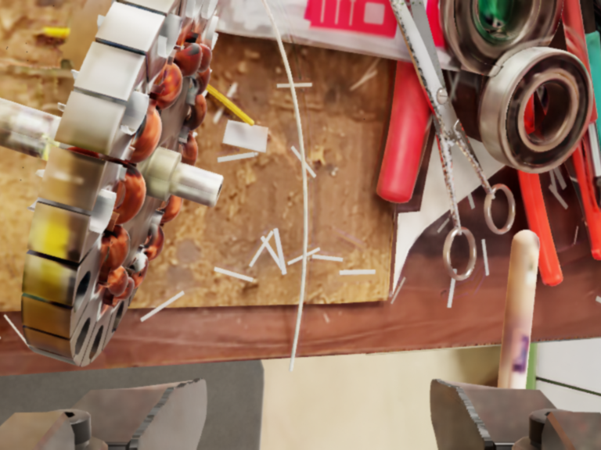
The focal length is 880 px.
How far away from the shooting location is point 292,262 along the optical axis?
1.291 feet

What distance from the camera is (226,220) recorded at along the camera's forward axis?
37.7 centimetres

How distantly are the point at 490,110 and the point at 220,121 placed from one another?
13.6 centimetres

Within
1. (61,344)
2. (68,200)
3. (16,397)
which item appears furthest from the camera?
(16,397)

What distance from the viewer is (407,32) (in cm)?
38.8

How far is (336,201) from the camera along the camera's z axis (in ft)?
1.33

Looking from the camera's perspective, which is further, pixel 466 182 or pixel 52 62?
pixel 466 182

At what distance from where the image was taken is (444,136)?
0.42m

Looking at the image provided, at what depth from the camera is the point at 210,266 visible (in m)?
0.38

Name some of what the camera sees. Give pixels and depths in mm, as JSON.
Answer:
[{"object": "round stator", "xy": [155, 107], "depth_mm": 246}, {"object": "scissors", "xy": [422, 58], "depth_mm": 397}, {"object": "ball bearing", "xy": [506, 100], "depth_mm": 416}, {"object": "small wooden stick", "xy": [526, 257], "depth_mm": 187}]

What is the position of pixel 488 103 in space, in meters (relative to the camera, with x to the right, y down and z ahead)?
(0.091, -0.059, 0.424)

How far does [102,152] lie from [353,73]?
20.4cm

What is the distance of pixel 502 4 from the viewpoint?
1.414ft

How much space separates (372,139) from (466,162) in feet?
0.20

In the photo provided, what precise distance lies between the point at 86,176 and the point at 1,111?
0.08 m

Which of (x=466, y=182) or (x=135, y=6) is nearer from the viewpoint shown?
(x=135, y=6)

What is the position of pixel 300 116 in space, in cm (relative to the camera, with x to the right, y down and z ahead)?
(0.0, -4.9, 39.2)

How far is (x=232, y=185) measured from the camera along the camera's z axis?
37.7 centimetres
